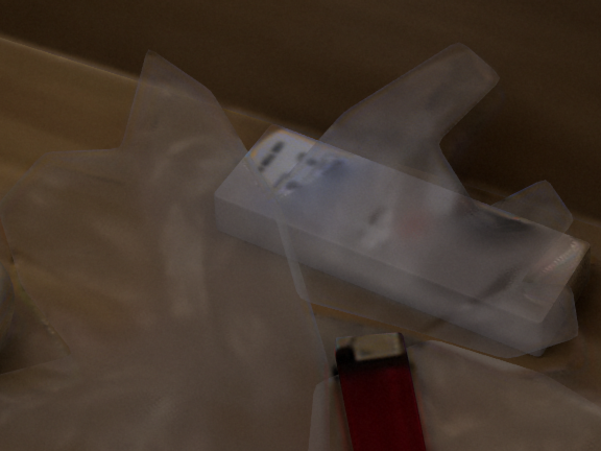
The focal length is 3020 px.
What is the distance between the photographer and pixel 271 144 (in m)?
0.97

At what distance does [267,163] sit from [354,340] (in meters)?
0.08

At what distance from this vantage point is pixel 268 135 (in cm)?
97.7

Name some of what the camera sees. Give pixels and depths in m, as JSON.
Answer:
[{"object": "red lighter", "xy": [390, 424], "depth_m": 0.893}]

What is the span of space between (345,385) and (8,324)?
10.6 cm

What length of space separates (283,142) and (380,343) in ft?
0.30

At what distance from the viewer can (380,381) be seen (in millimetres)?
905

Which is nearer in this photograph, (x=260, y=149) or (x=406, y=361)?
(x=406, y=361)

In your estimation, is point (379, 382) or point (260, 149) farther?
point (260, 149)

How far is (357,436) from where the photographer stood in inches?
35.06

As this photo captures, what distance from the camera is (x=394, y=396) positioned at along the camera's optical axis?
90.1 centimetres

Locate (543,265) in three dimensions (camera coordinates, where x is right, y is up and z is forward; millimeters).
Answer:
(75, -12, 931)

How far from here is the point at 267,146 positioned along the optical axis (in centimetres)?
97.3

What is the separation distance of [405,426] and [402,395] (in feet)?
0.04

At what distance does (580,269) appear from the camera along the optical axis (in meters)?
0.93

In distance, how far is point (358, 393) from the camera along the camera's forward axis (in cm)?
90.2

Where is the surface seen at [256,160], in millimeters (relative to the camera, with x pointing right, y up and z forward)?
(-14, 21, 968)
